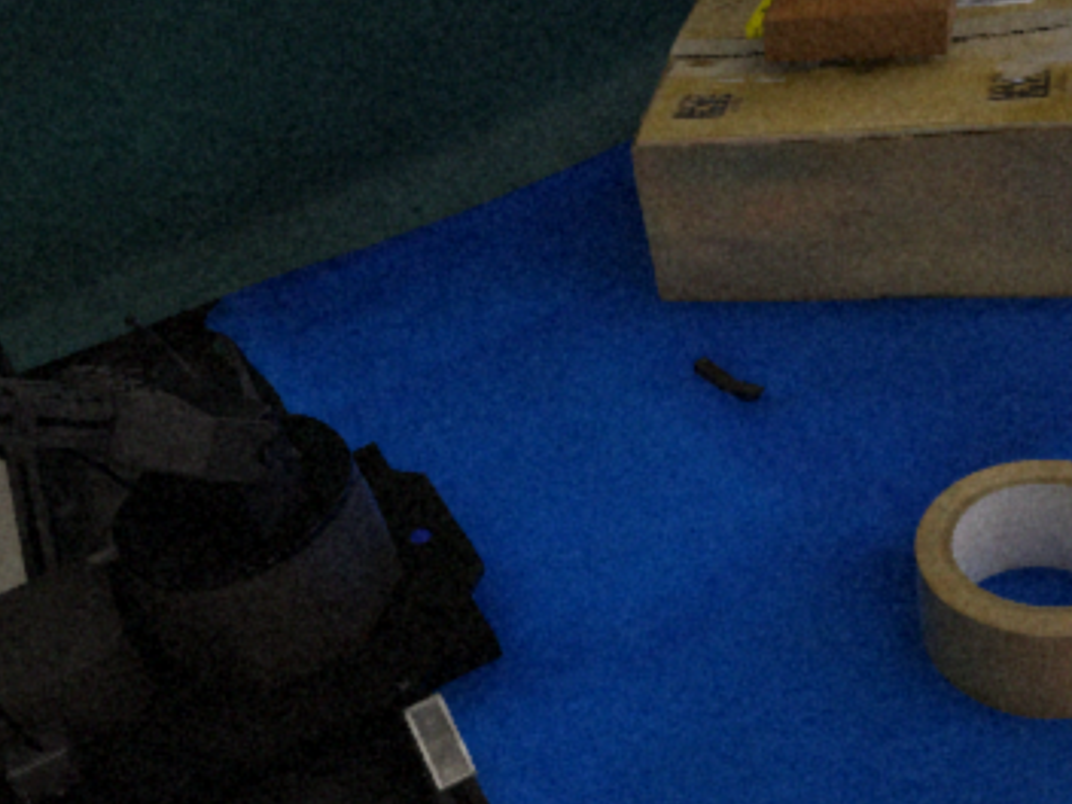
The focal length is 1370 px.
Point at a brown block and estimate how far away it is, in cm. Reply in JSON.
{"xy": [915, 25], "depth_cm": 78.0}
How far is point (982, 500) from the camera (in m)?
0.620
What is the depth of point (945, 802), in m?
0.570
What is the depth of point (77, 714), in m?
0.661
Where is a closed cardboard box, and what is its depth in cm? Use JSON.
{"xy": [784, 223], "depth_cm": 81.3}
